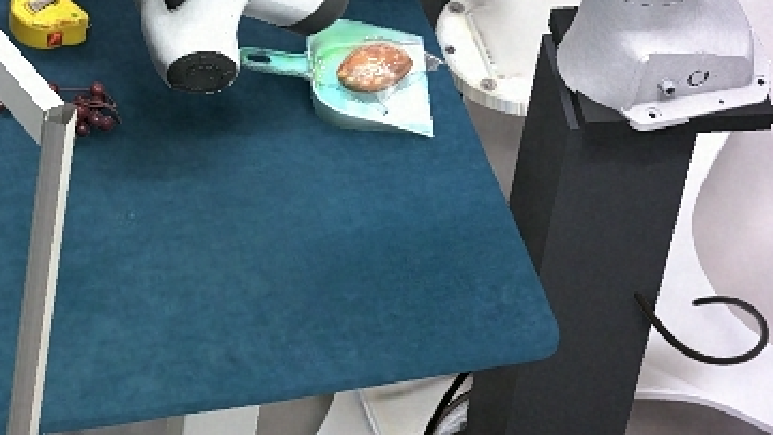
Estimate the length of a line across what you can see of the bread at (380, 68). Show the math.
Real size ≈ 7.2 cm
Edge pixels: (365, 102), (394, 41)
Size in the image = √((394 - 365)² + (102 - 41)²) = 68 px
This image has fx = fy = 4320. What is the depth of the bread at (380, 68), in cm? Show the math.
Depth = focal length · real size / size in the image = 4320 · 7.2 / 68 = 457.4 cm
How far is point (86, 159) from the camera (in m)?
4.379
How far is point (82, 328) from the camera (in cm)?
421.7
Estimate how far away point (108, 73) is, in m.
4.469
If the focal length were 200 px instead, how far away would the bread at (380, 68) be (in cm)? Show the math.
Depth = focal length · real size / size in the image = 200 · 7.2 / 68 = 21.2 cm
